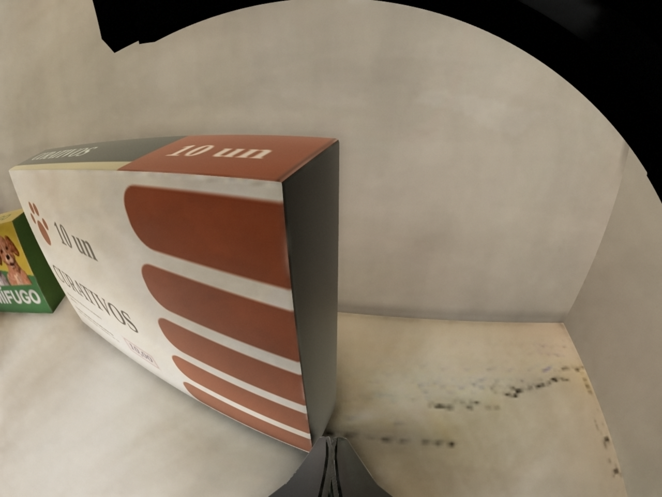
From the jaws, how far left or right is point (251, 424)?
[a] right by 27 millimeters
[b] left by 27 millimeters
[b] left by 27 millimeters
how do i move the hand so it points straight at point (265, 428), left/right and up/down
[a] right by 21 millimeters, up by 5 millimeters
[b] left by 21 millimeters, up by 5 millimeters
[b] left by 21 millimeters, up by 5 millimeters
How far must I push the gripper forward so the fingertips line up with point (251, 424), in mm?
10 millimeters
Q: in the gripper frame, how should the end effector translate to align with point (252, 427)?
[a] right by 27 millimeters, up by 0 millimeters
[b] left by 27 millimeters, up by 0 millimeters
[b] left by 27 millimeters, up by 0 millimeters
